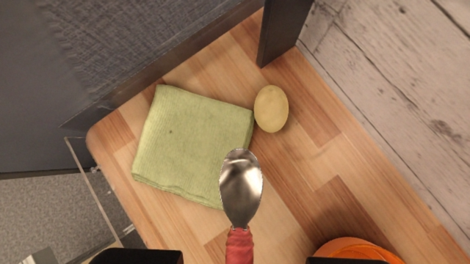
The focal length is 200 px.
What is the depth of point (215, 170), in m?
0.199
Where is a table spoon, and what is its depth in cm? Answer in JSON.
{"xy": [245, 195], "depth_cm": 14.2}
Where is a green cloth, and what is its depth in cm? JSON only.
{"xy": [170, 141], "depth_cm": 20.6}
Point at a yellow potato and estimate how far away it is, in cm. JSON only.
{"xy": [271, 116], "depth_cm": 18.2}
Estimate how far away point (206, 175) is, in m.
0.199
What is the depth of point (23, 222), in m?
0.829
